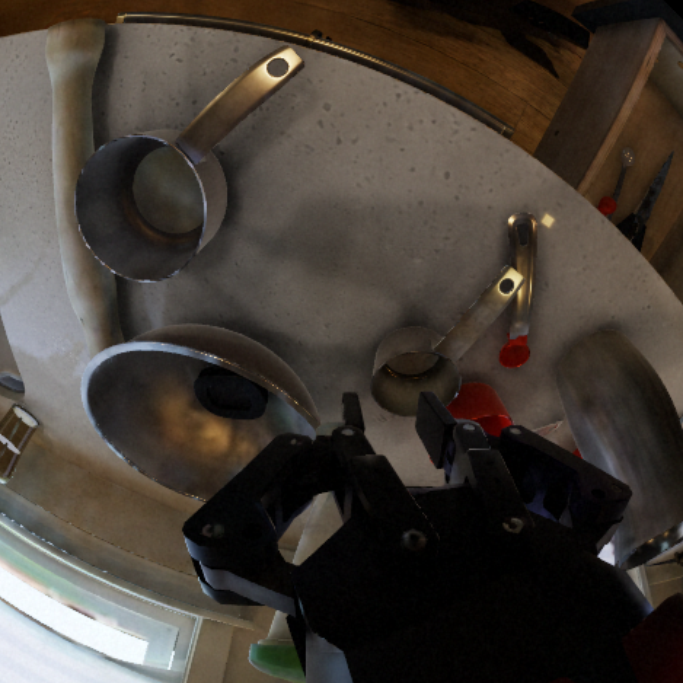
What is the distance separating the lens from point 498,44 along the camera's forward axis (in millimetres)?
690

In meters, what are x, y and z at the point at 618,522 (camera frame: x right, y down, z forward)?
(0.089, 0.054, 0.075)

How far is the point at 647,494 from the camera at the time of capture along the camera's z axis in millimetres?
129

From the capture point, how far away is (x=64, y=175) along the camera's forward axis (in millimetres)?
143

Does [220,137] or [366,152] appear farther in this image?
[366,152]

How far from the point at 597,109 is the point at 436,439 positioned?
0.31 meters

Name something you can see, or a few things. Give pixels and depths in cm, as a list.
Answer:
- tall steel cup (632, 450): 15.2 cm
- measuring spoon (510, 353): 24.1 cm
- small steel measuring cup (405, 363): 25.8 cm

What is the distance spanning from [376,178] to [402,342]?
0.10 m

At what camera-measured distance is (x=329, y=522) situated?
34.2 centimetres

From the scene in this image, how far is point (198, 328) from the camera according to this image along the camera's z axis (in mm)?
196

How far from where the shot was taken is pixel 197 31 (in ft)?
0.41

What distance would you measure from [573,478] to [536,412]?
0.724ft

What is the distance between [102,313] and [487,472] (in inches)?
9.97

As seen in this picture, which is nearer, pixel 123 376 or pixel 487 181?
pixel 487 181

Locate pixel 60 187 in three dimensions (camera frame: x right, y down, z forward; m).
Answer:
(-0.167, -0.098, 0.147)

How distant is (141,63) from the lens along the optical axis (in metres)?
0.13

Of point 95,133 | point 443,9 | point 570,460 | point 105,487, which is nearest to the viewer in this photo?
point 570,460

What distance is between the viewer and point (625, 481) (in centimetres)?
14.9
